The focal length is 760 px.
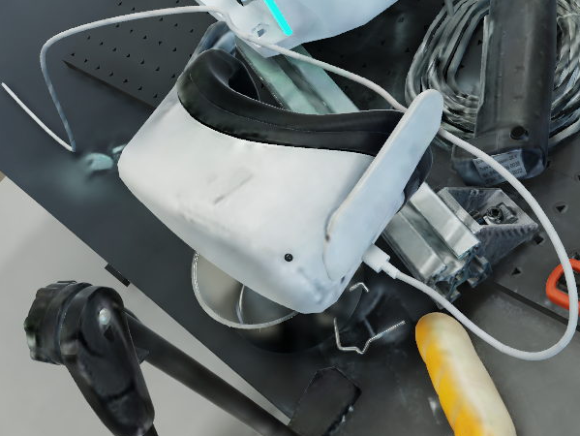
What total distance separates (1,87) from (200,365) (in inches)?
23.12

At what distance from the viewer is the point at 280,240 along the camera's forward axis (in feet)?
1.250

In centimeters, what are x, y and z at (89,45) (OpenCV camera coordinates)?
(-20.9, -18.0, 78.5)

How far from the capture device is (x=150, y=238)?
24.32 inches

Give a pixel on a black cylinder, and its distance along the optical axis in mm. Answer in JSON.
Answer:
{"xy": [519, 68], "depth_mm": 474}

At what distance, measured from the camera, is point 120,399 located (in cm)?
28.6

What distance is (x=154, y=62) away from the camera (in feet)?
2.375

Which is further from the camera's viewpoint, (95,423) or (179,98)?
(95,423)

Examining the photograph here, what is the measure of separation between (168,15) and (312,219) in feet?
1.452

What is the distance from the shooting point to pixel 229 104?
430 mm

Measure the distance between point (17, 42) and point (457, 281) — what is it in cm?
63.5

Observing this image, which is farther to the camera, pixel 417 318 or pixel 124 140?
pixel 124 140

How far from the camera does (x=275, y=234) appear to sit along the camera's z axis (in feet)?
1.250

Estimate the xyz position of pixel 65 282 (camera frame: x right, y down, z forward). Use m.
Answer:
(-0.088, 0.025, 0.297)

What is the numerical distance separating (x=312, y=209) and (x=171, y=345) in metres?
0.099

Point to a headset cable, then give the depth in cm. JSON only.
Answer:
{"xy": [374, 260], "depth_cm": 40.4}

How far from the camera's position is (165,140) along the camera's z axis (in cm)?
44.0

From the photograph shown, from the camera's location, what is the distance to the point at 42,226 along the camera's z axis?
184.2 cm

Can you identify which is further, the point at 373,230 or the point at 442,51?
the point at 442,51
